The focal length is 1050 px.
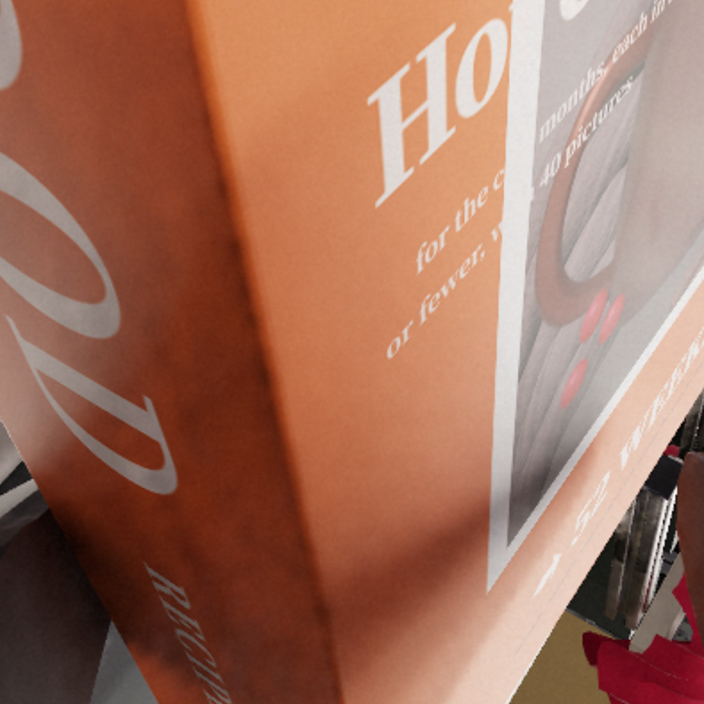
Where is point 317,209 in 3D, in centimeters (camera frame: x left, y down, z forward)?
(0.2, -0.8, 6.1)

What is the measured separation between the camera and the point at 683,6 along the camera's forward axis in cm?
10.0

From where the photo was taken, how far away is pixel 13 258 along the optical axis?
0.246ft

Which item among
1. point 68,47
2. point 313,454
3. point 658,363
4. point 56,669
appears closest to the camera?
point 68,47

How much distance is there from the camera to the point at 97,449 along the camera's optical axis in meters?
0.093

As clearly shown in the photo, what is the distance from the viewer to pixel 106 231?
64 mm

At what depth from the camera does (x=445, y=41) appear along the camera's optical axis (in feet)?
0.213

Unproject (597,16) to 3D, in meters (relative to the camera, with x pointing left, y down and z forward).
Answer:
(-0.020, -0.027, 0.084)

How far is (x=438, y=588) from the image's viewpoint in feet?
0.373

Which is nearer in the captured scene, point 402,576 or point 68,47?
point 68,47

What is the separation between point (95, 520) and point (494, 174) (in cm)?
5.7

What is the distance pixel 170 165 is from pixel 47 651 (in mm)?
84

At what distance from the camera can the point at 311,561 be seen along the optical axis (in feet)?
0.270

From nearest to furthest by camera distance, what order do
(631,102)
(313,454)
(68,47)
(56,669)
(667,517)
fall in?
(68,47)
(313,454)
(631,102)
(56,669)
(667,517)

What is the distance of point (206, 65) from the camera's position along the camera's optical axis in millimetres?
48

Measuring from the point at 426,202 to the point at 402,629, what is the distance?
2.13 inches

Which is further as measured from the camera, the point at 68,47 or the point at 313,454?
the point at 313,454

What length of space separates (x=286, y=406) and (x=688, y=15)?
0.063 m

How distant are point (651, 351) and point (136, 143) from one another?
0.377 feet

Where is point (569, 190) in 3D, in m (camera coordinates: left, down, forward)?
(-0.020, -0.015, 0.095)

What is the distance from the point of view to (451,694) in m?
0.139

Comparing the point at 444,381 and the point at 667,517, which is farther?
the point at 667,517
